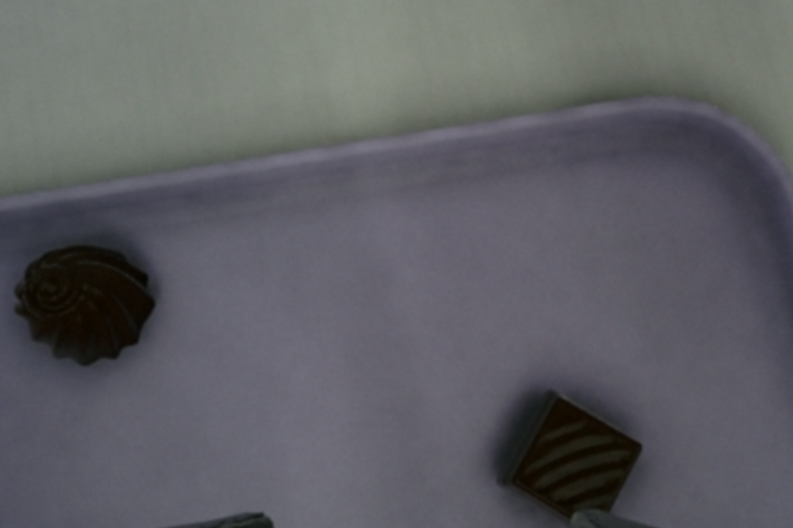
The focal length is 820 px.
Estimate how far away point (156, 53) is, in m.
0.23
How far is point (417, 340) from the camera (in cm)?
20.7
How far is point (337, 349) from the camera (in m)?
0.21
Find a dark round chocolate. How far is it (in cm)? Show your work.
Position in the image: (70, 281)
Edge pixels: (30, 263), (138, 342)
Apparent span = √((138 - 30)² + (342 - 263)²) = 134 px
True span ≈ 3.0 cm
Depth = focal length × true span / apparent span = 820 × 3.0 / 134 = 18.4 cm
